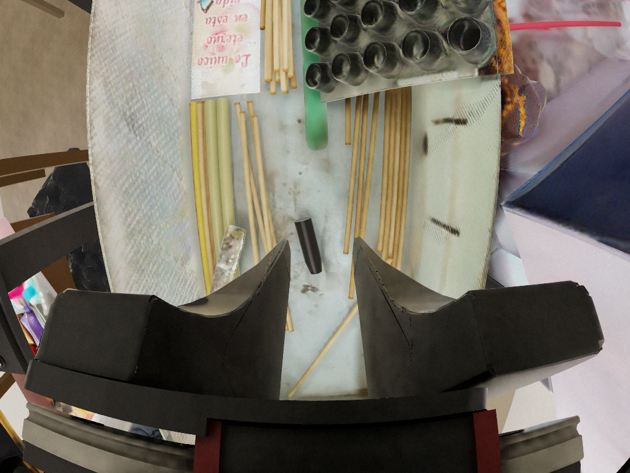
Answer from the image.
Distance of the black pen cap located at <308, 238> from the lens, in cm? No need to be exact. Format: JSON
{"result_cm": 19}
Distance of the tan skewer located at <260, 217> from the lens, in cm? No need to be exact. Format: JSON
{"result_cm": 19}
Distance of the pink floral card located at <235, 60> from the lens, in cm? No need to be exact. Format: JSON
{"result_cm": 17}
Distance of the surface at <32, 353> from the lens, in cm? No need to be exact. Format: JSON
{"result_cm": 25}
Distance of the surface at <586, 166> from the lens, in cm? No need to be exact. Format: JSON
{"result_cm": 8}
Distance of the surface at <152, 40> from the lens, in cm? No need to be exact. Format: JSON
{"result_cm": 12}
